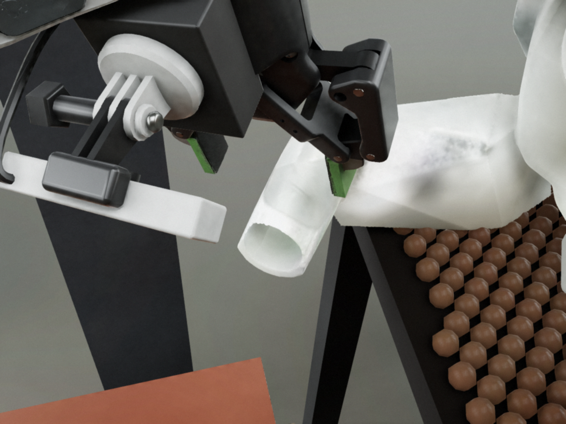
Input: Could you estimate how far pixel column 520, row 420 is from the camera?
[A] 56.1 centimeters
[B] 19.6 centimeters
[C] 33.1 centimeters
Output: C
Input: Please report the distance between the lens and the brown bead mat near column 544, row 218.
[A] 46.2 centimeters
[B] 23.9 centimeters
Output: A
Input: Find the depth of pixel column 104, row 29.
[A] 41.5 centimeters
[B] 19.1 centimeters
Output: B
